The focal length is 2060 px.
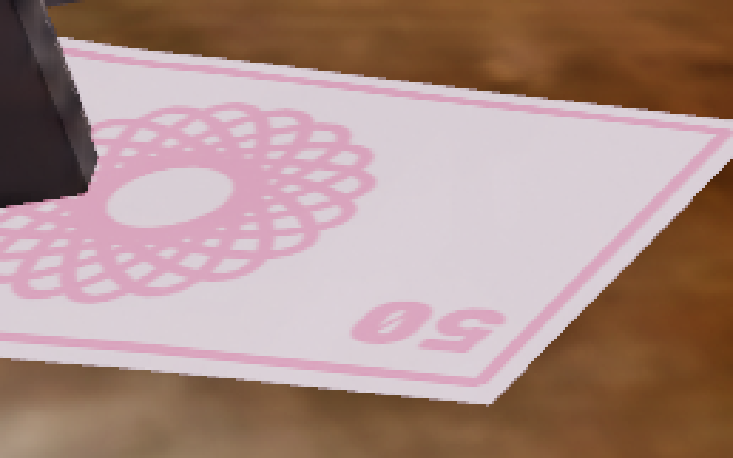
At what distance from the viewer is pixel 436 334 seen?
0.237 metres

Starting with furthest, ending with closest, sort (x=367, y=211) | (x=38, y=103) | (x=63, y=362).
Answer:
(x=367, y=211) > (x=63, y=362) > (x=38, y=103)

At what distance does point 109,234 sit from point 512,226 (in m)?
0.050

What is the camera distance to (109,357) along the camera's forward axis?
228 millimetres

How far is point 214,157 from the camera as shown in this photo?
0.262 m

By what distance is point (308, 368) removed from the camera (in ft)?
0.754

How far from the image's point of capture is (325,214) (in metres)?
0.254

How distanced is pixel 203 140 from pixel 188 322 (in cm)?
3.7

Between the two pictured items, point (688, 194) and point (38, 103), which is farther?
point (688, 194)

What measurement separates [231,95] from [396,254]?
1.53 inches

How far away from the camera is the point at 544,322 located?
241mm

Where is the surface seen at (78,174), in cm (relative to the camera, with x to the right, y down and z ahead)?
(-3.0, -0.6, 21.3)

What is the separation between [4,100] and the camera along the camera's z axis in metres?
0.207

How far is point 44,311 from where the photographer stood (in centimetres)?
23.4

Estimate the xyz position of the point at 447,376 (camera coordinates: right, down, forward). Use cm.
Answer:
(0.9, 1.7, 23.1)

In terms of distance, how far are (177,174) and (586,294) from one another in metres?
0.053

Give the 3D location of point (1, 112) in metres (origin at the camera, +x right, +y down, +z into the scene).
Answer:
(-0.037, -0.012, 0.208)

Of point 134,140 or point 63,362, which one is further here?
point 134,140

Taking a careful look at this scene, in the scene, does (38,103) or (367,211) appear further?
(367,211)

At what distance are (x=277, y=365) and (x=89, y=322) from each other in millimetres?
22

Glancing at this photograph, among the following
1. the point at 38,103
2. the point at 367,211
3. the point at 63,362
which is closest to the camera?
the point at 38,103

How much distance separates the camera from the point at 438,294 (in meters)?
0.243

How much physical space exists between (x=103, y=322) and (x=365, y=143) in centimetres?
5.0
